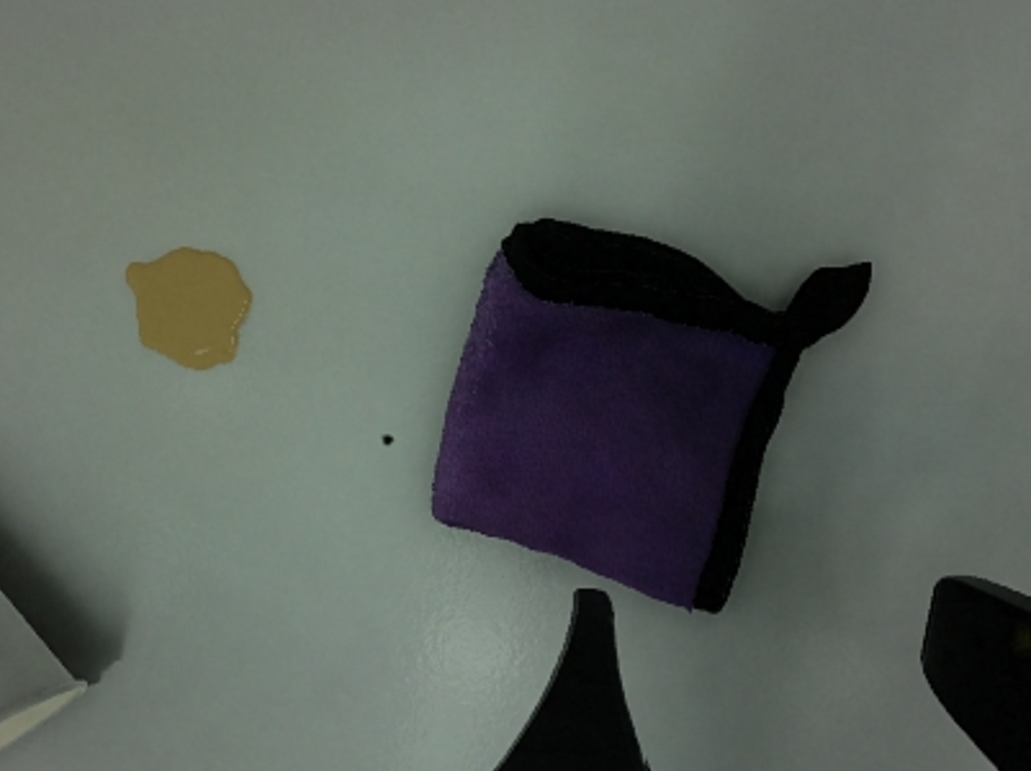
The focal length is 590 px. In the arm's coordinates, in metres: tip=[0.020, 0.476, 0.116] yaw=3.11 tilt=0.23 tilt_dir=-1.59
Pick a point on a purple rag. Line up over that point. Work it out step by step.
Purple rag: pixel (582, 397)
Spot straight below the gripper: (664, 517)
Gap right in the image ≈ -0.026 m
Gap up in the image ≈ 0.043 m
Image right, in the arm's axes = (cos(yaw), sin(yaw)) = (cos(3.11), sin(3.11)) = (-1.000, 0.032)
Image up, in the arm's axes = (-sin(yaw), cos(yaw)) = (-0.032, -1.000)
Move = gap right × image right + gap up × image up = -0.026 × (-1.000, 0.032) + 0.043 × (-0.032, -1.000) = (0.025, -0.044) m
Goal = tip + move = (0.020, 0.476) + (0.025, -0.044) = (0.045, 0.432) m
Length of the move = √(0.025² + (-0.044)²) = 0.051 m
Lined up to begin with (within 0.02 m)? 0.051 ≥ 0.02, so no
